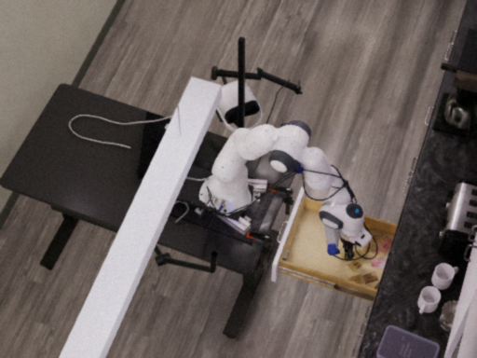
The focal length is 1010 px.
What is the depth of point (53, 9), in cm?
501.7
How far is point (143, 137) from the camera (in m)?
4.514
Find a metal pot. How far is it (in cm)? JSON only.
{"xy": [458, 117], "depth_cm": 434.8}
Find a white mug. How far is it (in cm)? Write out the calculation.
Pixel: (439, 277)
Edge pixels: (434, 270), (451, 280)
Size in pixels = √((451 − 434)² + (280 − 270)²) = 20 px
Physical size ≈ 7.8 cm
Distance = focal length × physical size ÷ size in pixels = 1010 × 7.8 ÷ 20 = 393.9 cm
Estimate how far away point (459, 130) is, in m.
4.406
